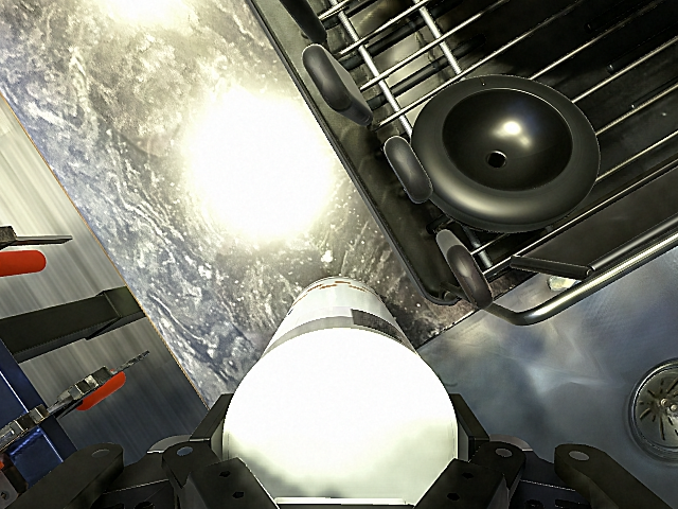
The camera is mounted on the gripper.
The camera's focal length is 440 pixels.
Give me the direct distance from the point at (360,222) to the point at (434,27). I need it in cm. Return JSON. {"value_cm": 13.3}
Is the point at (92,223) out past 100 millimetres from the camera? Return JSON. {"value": true}
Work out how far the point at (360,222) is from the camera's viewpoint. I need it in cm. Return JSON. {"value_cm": 31.7}
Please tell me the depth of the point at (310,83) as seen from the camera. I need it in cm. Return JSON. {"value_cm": 27.6}
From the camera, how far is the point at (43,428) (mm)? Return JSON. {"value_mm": 429}
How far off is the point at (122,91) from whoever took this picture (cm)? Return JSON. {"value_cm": 31.4}
